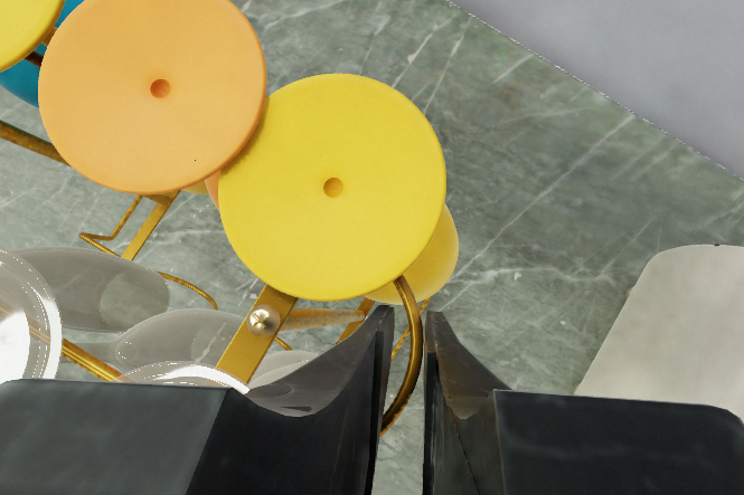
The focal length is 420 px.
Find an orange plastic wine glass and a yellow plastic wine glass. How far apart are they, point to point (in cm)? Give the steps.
Orange plastic wine glass: at (124, 94), depth ≈ 14.1 cm
Yellow plastic wine glass: at (310, 231), depth ≈ 13.7 cm
Difference across the image ≈ 8.0 cm
Depth difference = 14.1 - 13.7 = 0.4 cm
Total distance = sqrt(difference across the image^2 + depth difference^2) = sqrt(8.0^2 + 0.4^2) = 8.0 cm
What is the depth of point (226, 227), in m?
0.14
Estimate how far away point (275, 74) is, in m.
0.53
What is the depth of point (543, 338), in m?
0.49
